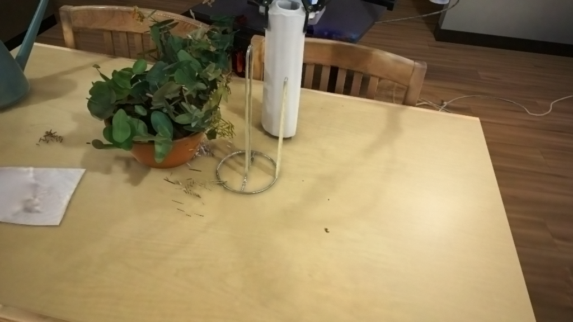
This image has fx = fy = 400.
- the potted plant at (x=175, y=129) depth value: 30.2 in
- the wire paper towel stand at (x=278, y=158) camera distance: 30.5 in
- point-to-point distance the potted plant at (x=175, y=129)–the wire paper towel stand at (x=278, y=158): 8.2 in
